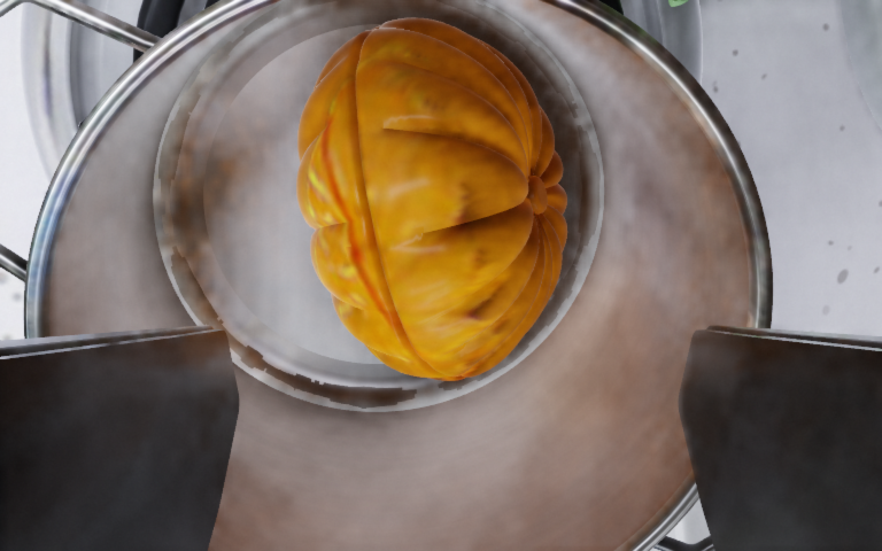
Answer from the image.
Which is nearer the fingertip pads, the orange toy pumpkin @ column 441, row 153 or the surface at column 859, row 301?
It would be the orange toy pumpkin @ column 441, row 153.
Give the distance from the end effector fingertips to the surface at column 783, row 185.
13.2 centimeters away.
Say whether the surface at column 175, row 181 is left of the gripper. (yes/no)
yes
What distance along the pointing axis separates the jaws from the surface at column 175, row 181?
Something like 7.2 centimeters.
